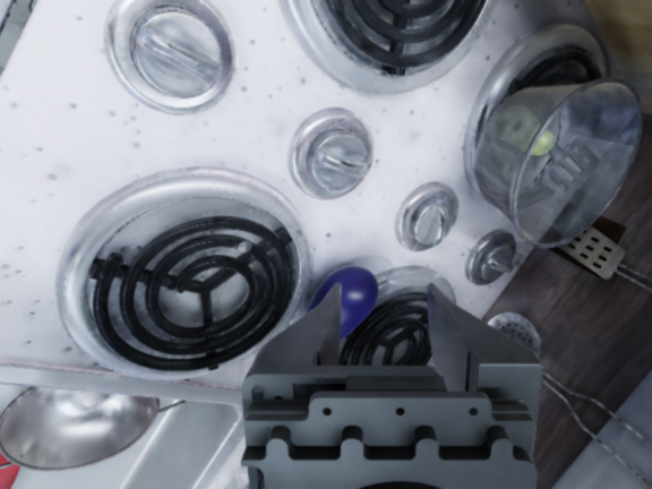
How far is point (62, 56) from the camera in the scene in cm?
18.0

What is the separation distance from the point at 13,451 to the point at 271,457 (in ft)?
0.92

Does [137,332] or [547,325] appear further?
[547,325]

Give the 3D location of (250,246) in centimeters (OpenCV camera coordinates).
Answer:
(-3.9, 0.1, 23.3)

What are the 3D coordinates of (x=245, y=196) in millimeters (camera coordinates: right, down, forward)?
(-41, -25, 228)

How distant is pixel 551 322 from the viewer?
1.159 ft

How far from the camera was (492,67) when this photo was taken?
269 millimetres

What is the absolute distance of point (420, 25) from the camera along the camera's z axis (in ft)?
0.75

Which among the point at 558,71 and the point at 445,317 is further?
the point at 558,71

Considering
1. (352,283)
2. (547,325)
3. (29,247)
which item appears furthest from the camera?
(547,325)

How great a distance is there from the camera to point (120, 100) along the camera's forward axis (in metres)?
0.20

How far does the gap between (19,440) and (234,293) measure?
0.19m

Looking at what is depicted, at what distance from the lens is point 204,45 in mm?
188

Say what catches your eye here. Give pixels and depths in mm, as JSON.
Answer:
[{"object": "dial", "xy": [177, 56], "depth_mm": 177}, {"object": "silver metal bowl", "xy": [32, 439], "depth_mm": 319}, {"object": "metal slotted spatula", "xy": [612, 265], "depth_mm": 319}]

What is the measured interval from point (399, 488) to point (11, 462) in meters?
0.30

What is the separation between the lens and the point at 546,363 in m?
0.35

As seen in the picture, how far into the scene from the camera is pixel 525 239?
0.25 metres

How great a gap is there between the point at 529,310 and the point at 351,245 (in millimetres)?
193
